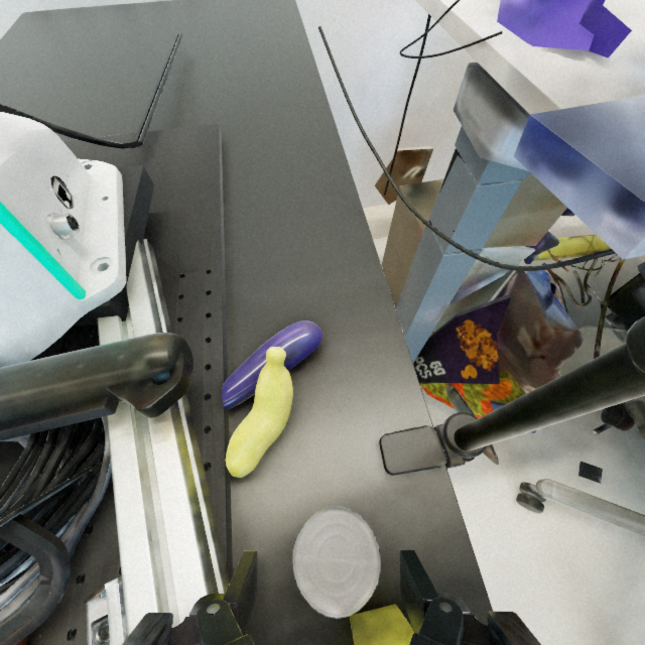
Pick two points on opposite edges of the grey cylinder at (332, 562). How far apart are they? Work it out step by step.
Real size ≈ 4.4 cm
Opposite edges: (292, 562), (380, 562)
Size in pixels = 380 - 292 = 88 px
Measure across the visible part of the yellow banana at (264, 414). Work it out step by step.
Real size ≈ 2.7 cm
Opposite edges: (252, 409), (285, 423)
Size in pixels = sqrt((285 - 252)^2 + (423 - 409)^2) = 36 px
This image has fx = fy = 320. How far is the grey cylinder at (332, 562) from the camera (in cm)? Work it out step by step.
Distance = focal length * real size / size in pixels = 320 * 4.4 / 88 = 16.0 cm
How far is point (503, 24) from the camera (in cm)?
35.2
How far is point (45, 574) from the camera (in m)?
0.170
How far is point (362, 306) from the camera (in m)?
0.304
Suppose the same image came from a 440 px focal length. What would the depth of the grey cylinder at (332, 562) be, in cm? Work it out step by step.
Distance = focal length * real size / size in pixels = 440 * 4.4 / 88 = 22.0 cm
